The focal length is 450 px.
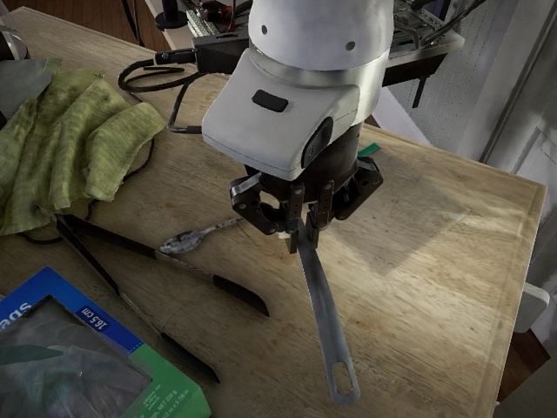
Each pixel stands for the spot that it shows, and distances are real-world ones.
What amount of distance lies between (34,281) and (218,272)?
18.6 centimetres

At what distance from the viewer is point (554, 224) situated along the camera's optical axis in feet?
4.27

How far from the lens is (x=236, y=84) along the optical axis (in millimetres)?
268

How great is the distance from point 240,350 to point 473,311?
0.25 m

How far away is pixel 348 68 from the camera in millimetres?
251

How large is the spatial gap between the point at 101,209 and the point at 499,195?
1.712 feet

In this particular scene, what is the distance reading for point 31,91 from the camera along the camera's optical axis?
0.59m

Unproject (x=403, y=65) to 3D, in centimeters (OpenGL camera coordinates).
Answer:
(27.7, 31.7, -100.6)

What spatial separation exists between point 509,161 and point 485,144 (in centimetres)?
9.7

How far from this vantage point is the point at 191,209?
58.3cm

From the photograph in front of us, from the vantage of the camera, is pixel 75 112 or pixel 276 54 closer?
pixel 276 54

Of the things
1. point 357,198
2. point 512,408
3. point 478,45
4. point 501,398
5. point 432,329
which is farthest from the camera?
point 478,45

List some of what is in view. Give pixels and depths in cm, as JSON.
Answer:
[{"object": "slotted spatula", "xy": [337, 343], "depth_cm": 38.1}, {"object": "metal spoon", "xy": [185, 242], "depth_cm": 54.6}]

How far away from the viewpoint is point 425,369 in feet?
1.47

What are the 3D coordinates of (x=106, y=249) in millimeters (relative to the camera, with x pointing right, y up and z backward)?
(-204, -48, -540)

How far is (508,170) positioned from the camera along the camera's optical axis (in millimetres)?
1429

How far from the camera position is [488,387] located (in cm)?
44.1

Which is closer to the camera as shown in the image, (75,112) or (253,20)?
(253,20)
